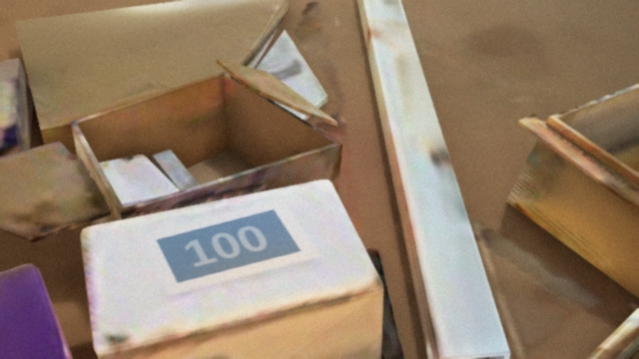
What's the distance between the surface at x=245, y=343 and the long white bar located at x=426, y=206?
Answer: 0.191 meters
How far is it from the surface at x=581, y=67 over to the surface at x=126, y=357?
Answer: 0.514 meters
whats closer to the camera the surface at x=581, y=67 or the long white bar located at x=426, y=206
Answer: the long white bar located at x=426, y=206
